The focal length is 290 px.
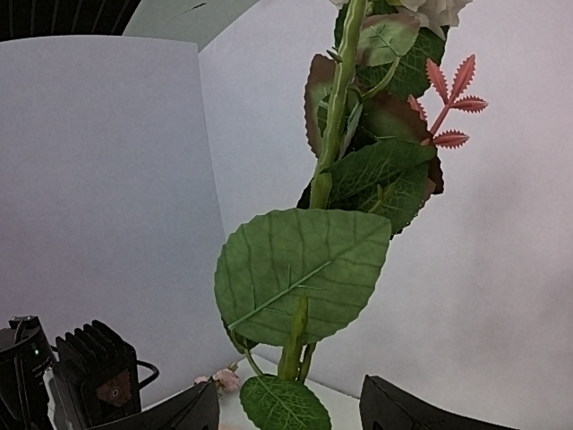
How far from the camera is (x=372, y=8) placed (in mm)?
83

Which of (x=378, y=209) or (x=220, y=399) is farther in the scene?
(x=220, y=399)

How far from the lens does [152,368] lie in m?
0.189

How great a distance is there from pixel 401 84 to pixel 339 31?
3.0cm

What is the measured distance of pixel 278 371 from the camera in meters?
0.065

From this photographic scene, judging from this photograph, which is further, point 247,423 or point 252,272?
point 247,423

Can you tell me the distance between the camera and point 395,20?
65mm

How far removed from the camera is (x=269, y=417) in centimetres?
4.7

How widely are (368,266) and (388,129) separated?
0.031m

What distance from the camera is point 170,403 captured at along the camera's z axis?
0.052m

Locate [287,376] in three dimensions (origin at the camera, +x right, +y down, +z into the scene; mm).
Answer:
(0, 38, 61)

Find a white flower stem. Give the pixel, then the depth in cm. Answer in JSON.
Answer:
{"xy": [362, 209], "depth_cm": 6.4}

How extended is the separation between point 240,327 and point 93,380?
0.067 m

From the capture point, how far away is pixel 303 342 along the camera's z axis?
62 millimetres

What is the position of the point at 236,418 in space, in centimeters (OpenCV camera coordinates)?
(-11.3, 46.1, 53.6)

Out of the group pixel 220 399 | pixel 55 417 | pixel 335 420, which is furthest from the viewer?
pixel 220 399

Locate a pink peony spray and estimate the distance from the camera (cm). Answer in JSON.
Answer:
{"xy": [223, 376], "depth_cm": 63.5}

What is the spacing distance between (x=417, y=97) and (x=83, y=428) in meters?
0.187

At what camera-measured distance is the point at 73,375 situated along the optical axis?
2.75 inches
